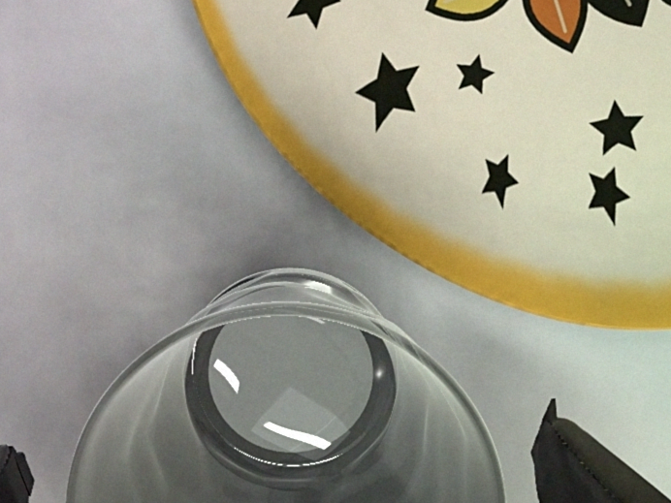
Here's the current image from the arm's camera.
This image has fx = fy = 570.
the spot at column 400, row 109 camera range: 15 centimetres
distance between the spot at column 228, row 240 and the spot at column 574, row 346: 11 centimetres
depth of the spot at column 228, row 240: 16 centimetres
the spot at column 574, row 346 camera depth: 18 centimetres
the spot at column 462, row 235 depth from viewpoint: 15 centimetres
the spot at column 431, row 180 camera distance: 15 centimetres
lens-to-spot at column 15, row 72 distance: 15 centimetres
